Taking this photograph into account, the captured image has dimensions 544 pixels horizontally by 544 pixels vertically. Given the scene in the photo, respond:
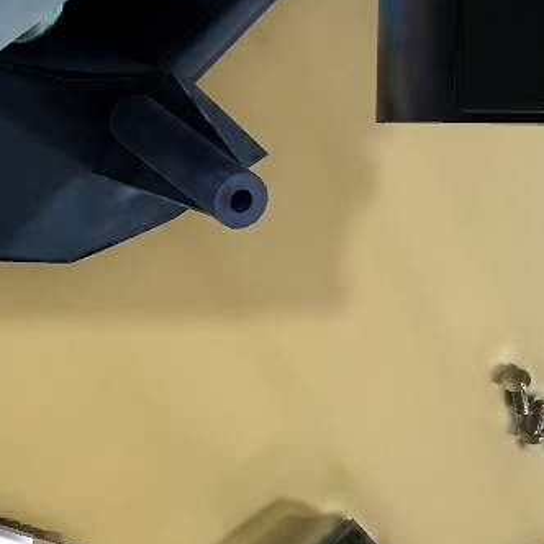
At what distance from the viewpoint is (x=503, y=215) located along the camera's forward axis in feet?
0.739

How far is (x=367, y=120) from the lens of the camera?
0.205 meters

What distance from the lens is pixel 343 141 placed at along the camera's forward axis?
0.204m

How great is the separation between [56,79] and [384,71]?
50mm

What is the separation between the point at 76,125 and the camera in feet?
0.500

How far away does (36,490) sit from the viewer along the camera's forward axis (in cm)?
20.2

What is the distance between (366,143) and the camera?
20.6cm

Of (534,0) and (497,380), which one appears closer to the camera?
(534,0)

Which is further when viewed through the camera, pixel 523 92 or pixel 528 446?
pixel 528 446

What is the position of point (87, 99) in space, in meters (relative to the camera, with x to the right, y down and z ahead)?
(-0.022, -0.021, 0.151)

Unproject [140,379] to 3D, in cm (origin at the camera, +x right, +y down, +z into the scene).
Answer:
(-2.1, 1.7, 20.3)

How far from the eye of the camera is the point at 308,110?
0.199 metres

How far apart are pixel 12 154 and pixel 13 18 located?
4.5cm

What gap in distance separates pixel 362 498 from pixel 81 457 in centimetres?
5.9

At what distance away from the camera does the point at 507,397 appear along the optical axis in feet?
0.796

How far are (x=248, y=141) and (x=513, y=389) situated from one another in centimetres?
9.8

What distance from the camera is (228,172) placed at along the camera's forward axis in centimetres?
12.8

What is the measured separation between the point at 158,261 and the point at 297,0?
4.6 cm

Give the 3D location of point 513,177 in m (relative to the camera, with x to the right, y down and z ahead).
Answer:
(0.043, -0.017, 0.223)
